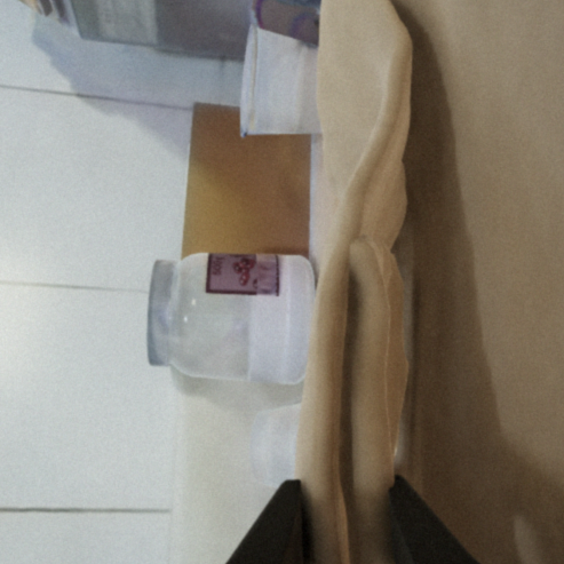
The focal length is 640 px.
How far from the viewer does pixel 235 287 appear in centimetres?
64.2

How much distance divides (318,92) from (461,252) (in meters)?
0.17

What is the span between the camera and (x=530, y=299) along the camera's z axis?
116mm

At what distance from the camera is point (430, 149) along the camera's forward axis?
0.23 metres

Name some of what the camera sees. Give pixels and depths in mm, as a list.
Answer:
- plastic jar (237,325): 634 mm

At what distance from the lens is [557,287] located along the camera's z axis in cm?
10.6

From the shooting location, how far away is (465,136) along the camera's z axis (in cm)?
17.0

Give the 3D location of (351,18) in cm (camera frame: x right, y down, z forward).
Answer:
(2.8, -10.5, 25.8)

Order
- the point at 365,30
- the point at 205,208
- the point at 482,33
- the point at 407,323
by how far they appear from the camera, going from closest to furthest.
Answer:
the point at 482,33 < the point at 365,30 < the point at 407,323 < the point at 205,208

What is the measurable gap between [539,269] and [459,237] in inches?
2.47

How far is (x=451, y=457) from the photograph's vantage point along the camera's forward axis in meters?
0.16

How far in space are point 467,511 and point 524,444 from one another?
44 millimetres

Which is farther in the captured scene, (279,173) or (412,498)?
(279,173)

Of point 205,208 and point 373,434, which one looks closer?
point 373,434

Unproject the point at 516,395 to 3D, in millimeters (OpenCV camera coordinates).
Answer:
(44, 21, 117)

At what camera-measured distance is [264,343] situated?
63.8 cm

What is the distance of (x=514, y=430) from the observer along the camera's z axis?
11.6cm

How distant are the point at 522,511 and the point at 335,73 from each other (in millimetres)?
225
